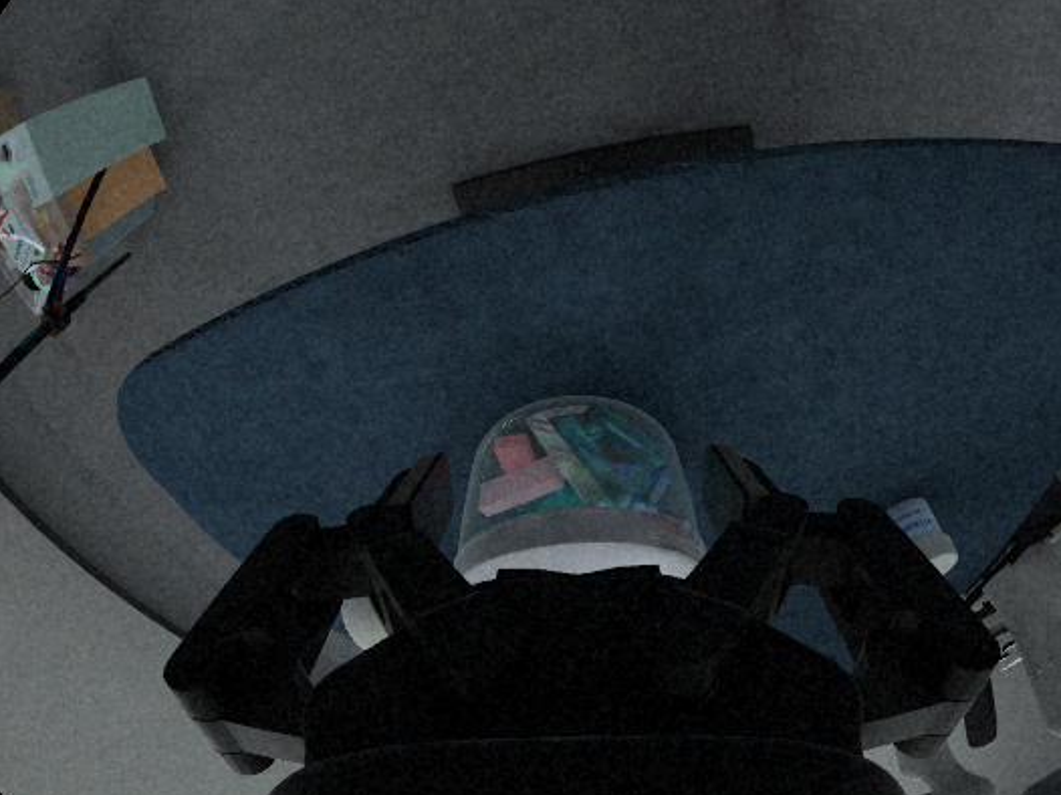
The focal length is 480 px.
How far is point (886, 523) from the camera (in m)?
0.090
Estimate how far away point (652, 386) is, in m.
0.196
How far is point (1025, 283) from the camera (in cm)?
15.8
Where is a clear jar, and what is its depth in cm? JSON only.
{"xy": [628, 467], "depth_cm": 16.7}
